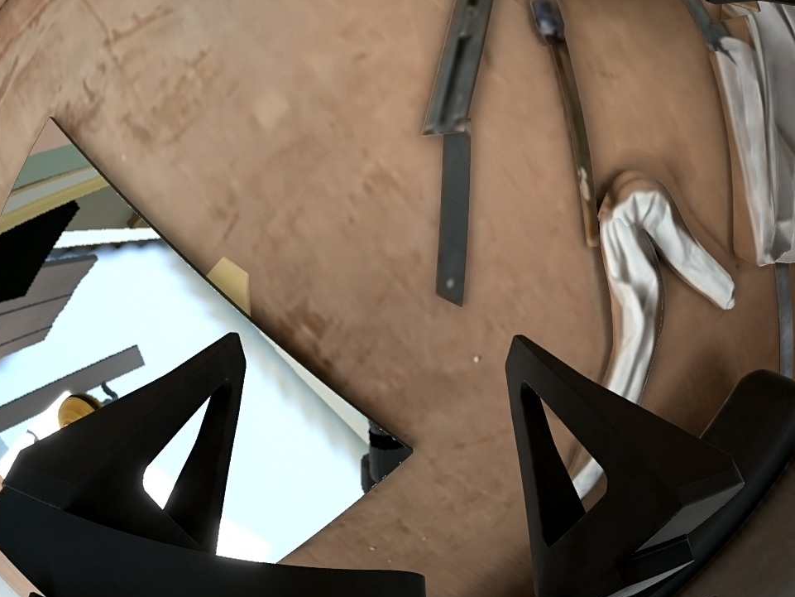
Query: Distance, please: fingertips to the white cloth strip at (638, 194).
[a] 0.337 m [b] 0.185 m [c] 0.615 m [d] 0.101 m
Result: [b]
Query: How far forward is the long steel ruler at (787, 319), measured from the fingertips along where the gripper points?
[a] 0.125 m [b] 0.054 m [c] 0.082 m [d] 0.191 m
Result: [c]
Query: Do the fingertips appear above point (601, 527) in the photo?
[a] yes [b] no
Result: [a]
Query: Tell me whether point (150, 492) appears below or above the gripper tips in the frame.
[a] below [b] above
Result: [a]
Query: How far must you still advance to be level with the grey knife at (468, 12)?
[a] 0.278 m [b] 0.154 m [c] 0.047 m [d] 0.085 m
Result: [b]
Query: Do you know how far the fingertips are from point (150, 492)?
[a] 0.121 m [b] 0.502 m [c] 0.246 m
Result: [c]
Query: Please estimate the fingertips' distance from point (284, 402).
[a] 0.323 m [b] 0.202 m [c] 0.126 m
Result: [c]
